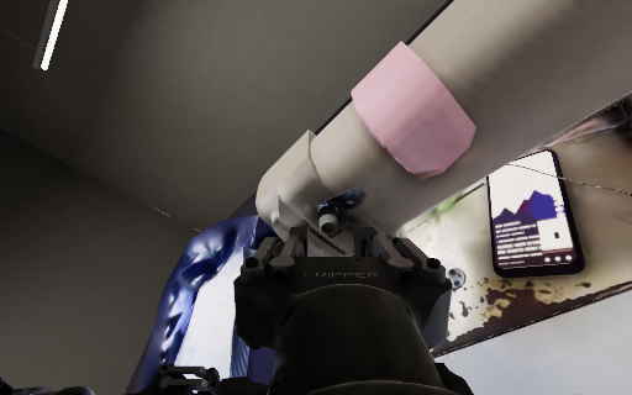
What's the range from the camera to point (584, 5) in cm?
14.5 cm
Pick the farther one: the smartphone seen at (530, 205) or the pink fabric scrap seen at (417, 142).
The smartphone
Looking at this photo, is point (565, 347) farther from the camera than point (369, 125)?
Yes
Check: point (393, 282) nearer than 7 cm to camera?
No
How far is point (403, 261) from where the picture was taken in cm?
12.4 cm
